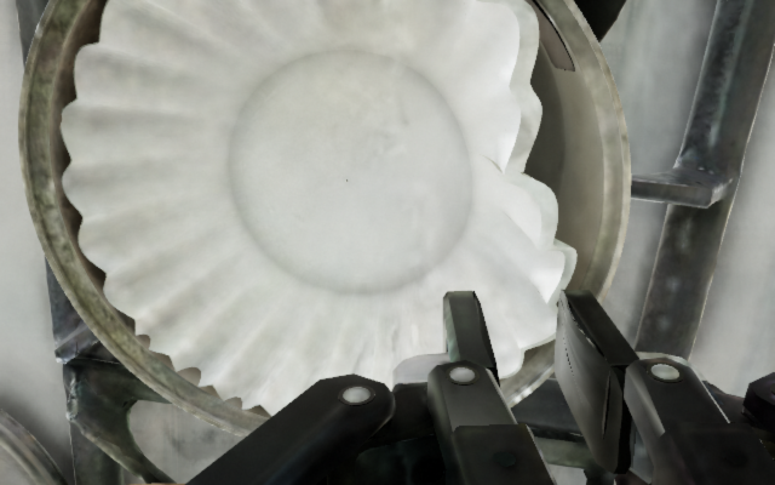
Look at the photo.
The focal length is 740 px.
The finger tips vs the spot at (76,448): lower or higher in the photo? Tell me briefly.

The finger tips are higher in the photo.

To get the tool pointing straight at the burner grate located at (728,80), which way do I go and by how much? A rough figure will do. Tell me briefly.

Roughly 8 cm to the right and 5 cm up.

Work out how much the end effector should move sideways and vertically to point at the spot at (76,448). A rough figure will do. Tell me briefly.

17 cm to the left and 13 cm down.

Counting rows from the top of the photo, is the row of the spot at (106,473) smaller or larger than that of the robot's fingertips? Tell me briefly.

The row number is larger for the spot at (106,473).

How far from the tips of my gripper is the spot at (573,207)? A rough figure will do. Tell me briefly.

About 6 cm from the spot at (573,207).

